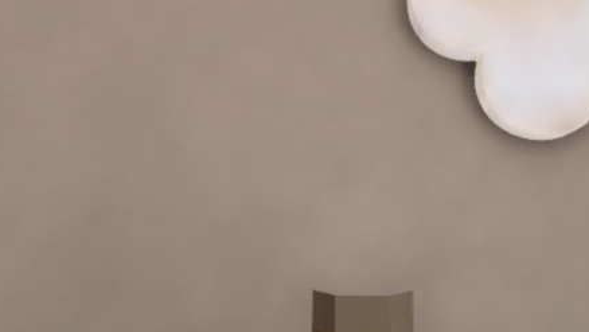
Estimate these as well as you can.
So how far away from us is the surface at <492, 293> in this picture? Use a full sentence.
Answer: The depth of the surface at <492, 293> is 17.1 cm.
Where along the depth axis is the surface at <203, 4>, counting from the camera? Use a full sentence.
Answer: Relative to the camera, the surface at <203, 4> sits at a depth of 20.3 cm.
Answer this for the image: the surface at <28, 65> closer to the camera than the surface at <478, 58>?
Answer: No.
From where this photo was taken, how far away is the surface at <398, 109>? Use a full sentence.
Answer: The surface at <398, 109> lies at roughly 18.6 cm from the camera.
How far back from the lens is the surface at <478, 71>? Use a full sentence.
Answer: The camera sees the surface at <478, 71> at a depth of 17.7 cm.
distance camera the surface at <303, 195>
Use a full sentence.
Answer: The camera sees the surface at <303, 195> at a depth of 18.6 cm.
